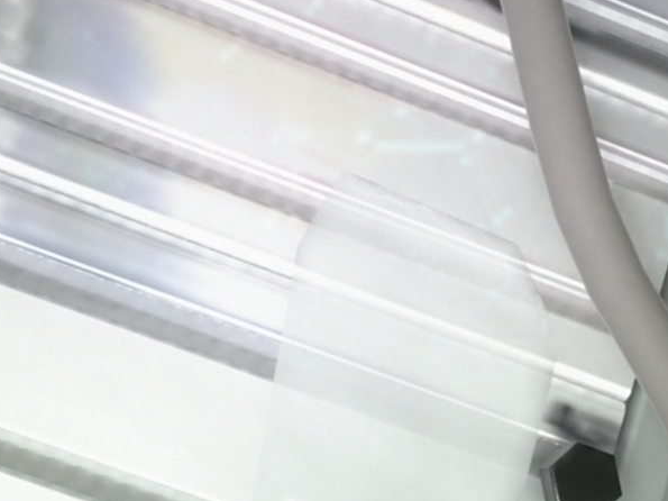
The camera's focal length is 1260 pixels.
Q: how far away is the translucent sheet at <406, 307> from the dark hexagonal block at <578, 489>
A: 62 mm
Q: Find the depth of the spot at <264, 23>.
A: 341 mm
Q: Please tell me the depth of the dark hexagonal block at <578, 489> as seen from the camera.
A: 310 mm
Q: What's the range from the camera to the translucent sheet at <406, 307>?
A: 312 mm
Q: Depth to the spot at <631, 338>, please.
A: 314 mm
